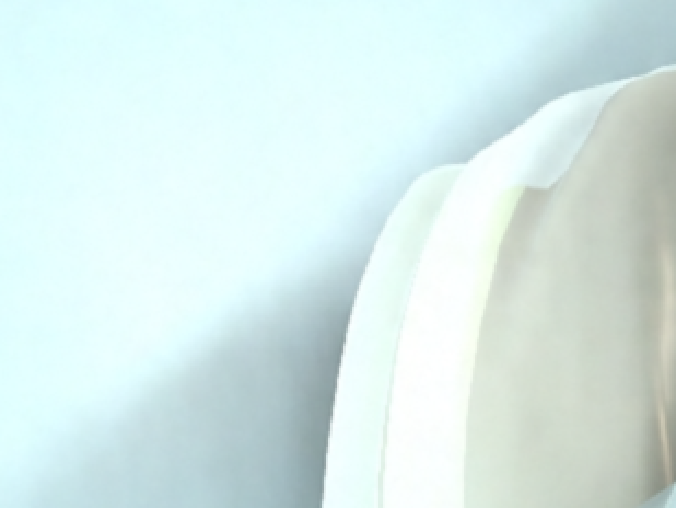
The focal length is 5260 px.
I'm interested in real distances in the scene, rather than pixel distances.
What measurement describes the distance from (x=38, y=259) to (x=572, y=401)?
0.15 metres

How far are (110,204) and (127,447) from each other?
0.097 ft

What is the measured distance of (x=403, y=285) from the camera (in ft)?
1.72

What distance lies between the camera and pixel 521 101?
59.9cm

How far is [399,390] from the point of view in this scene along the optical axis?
1.656 feet

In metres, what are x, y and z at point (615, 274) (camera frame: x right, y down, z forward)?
(0.024, 0.002, 0.454)

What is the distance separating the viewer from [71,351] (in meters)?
0.59

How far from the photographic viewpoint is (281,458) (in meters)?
0.58

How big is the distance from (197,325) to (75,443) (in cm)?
2.0

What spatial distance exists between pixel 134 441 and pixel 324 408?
2.1 centimetres

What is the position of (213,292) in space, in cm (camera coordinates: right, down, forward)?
(-1.4, 0.4, 58.9)

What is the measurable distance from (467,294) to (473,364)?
0.037 ft

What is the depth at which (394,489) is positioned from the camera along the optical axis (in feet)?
1.64

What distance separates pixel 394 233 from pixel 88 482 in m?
0.06

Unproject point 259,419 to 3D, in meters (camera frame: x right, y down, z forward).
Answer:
(-0.009, 0.018, 0.583)

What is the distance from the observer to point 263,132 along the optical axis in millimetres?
597

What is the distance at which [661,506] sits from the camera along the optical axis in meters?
0.43

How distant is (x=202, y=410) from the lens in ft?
1.91
